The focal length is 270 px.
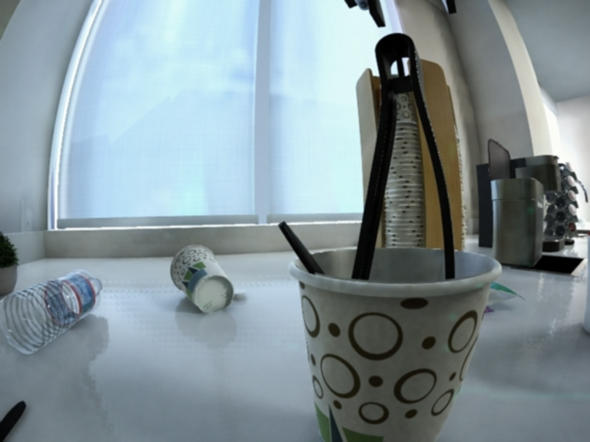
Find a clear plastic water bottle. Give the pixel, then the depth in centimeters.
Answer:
[34, 321], 14.9 centimeters

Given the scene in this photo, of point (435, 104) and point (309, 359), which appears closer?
point (309, 359)

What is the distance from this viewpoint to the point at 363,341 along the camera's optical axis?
7.3 centimetres

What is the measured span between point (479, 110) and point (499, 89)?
23.1 centimetres

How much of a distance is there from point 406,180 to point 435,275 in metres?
0.368

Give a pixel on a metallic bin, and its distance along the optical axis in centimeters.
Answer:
[518,239], 48.7 centimeters

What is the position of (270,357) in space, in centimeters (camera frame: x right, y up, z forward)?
(-2.3, -12.8, 22.6)

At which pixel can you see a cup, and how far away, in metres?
(208,282), 0.348 metres

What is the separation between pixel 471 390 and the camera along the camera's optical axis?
14.0 centimetres

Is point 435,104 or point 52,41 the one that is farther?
point 52,41

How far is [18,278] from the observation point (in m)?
0.379

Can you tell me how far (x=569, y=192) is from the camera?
66.1 cm

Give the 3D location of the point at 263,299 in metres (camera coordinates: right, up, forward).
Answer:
(-0.051, -0.126, 0.413)

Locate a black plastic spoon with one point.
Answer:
[287,231]

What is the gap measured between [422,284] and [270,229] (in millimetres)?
945

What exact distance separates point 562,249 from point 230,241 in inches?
48.86

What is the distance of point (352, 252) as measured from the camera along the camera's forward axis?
0.144 metres

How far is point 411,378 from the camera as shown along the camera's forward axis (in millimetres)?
68

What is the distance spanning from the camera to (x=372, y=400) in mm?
73

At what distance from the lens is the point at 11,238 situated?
0.480m

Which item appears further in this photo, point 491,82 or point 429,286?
point 491,82
